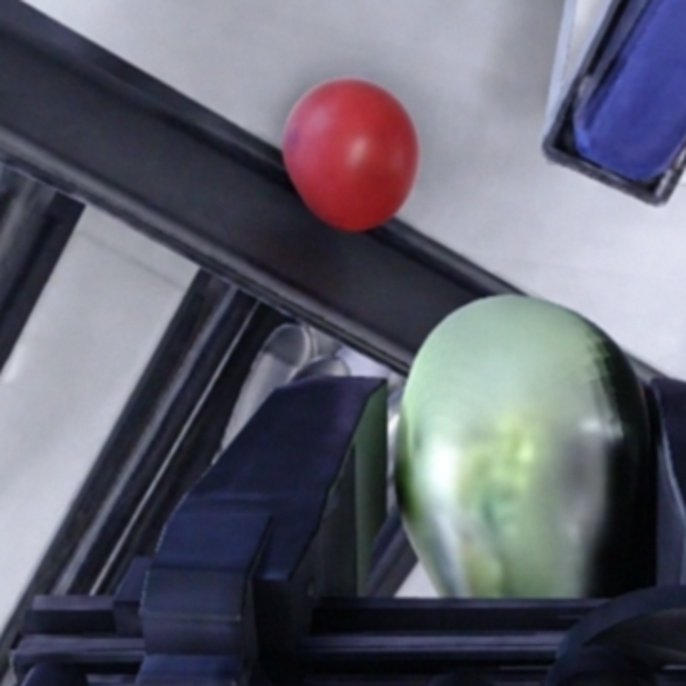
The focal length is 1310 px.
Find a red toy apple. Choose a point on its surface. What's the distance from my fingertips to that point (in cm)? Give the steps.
Where the fingertips would meet: pixel (508, 450), depth ≈ 17.7 cm
Red toy apple: pixel (325, 139), depth ≈ 26.6 cm
Forward = object depth − fingertip depth = 26.6 − 17.7 = 8.9 cm
Right of the fingertips ≈ -3.8 cm
Down from the fingertips ≈ -5.2 cm
Total distance = √(forward² + right² + down²) = √(8.9² + (-3.8)² + (-5.2)²) = 11.0 cm
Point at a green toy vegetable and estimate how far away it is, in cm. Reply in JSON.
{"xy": [531, 447], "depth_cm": 15.3}
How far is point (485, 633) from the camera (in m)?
0.137
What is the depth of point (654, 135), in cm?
23.6
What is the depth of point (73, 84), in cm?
28.5
